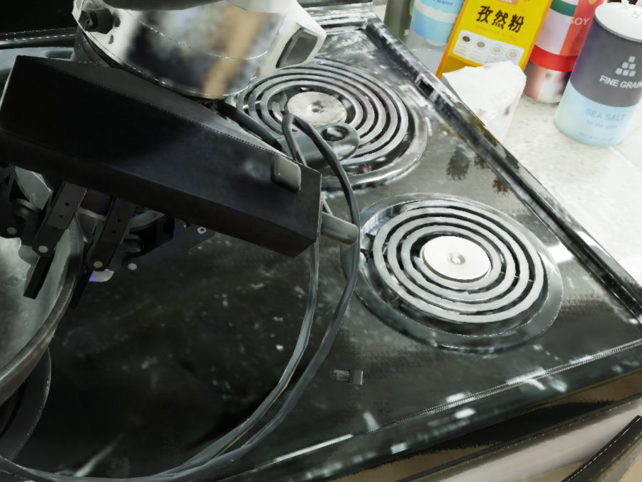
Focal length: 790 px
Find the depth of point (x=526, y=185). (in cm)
~75.4 centimeters
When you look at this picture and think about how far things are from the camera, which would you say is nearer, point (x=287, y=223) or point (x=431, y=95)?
point (x=287, y=223)
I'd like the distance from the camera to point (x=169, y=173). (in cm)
~31.0 centimeters
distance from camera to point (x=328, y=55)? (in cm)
~90.7 centimeters
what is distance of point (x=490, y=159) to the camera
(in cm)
~79.0 centimeters
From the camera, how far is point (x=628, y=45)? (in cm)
~85.3 centimeters
